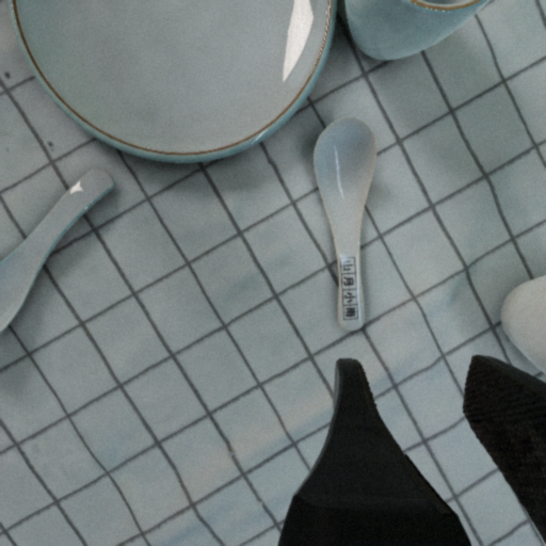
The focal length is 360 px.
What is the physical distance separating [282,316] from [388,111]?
148mm

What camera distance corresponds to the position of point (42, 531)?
240mm

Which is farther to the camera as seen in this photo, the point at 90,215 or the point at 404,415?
the point at 404,415

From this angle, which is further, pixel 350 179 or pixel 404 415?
pixel 404 415

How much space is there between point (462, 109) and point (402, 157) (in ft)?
0.160

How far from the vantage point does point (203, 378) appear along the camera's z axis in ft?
0.778

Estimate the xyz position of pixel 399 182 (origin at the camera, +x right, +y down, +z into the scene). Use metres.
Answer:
(0.082, -0.058, 0.232)

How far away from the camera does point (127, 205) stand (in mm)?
224

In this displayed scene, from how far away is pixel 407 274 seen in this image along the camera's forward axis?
0.237 metres

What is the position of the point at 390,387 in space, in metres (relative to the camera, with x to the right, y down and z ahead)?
(0.079, 0.077, 0.241)

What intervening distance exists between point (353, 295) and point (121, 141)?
16.5 cm

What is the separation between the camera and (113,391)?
234mm

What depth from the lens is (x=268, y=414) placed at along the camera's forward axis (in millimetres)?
241

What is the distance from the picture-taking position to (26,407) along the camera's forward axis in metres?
0.233

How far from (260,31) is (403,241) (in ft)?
0.512

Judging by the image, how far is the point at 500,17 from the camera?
22.4 centimetres

